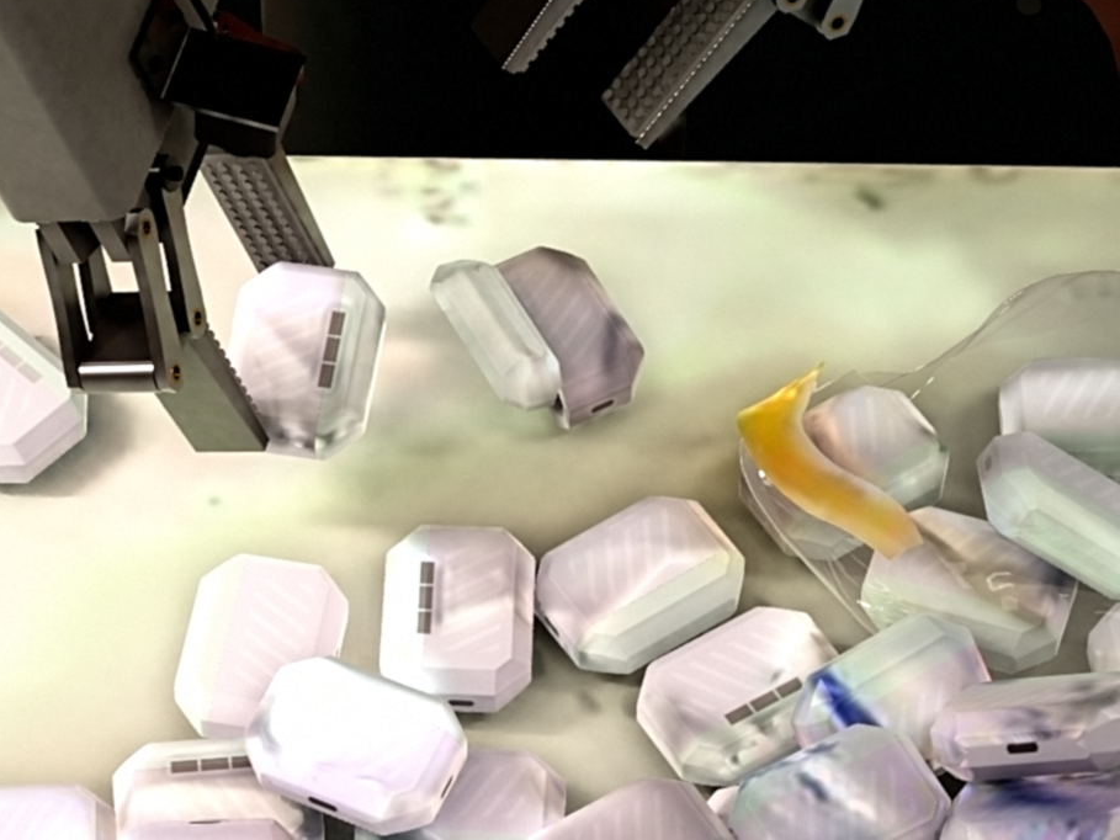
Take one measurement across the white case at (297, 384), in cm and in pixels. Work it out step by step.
True size ≈ 5.9 cm
Edge pixels: (284, 455), (320, 266)
Size in the image = √((320 − 284)² + (455 − 266)²) = 192 px
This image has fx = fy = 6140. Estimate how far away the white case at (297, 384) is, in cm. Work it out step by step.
Depth = focal length × true size / size in the image = 6140 × 5.9 / 192 = 188.7 cm
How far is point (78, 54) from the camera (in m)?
1.674
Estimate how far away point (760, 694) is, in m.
1.756
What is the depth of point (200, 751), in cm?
174.8
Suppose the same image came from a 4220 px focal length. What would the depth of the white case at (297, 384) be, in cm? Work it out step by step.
Depth = focal length × true size / size in the image = 4220 × 5.9 / 192 = 129.7 cm
